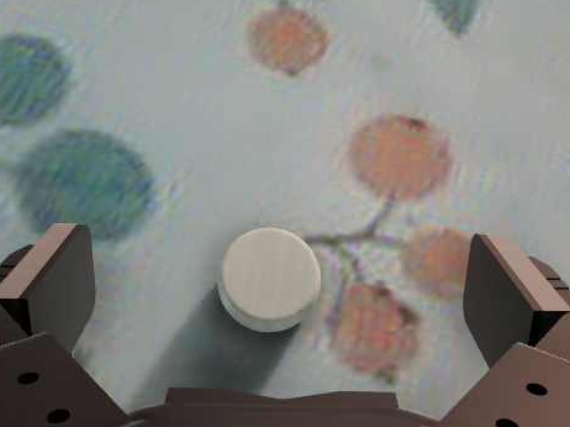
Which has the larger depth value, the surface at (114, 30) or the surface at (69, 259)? The surface at (114, 30)
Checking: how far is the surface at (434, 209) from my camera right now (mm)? 170mm
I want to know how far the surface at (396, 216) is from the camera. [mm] 168mm
